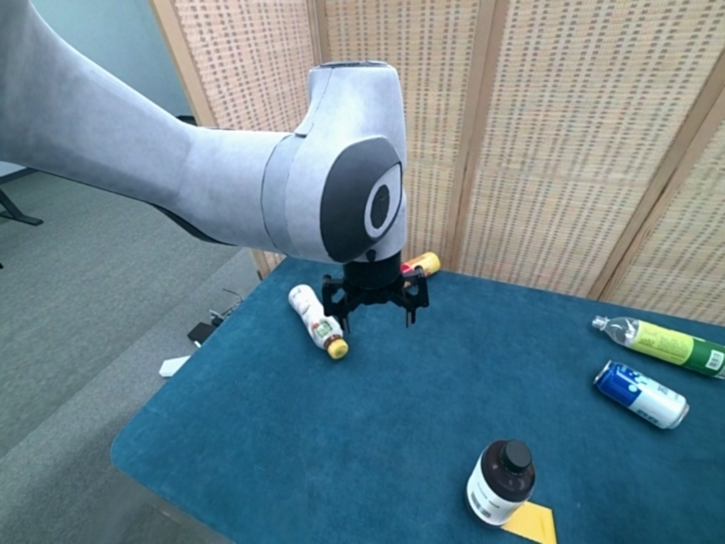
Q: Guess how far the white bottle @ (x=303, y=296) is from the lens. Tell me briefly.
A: Somewhere near 75.5 cm.
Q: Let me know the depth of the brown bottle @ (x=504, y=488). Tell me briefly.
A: 35.4 cm, roughly.
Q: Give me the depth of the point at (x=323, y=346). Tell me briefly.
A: Maybe 67.1 cm.
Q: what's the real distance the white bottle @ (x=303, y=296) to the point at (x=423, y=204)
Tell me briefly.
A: Best guess: 59.7 cm.
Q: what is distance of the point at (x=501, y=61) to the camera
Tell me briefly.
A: Looks like 77.9 cm.
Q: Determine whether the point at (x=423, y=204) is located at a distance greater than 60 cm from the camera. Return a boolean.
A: true
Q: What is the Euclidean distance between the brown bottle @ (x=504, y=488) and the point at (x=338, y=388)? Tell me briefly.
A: ~35.1 cm
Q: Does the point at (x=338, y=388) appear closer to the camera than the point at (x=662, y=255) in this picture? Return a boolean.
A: true
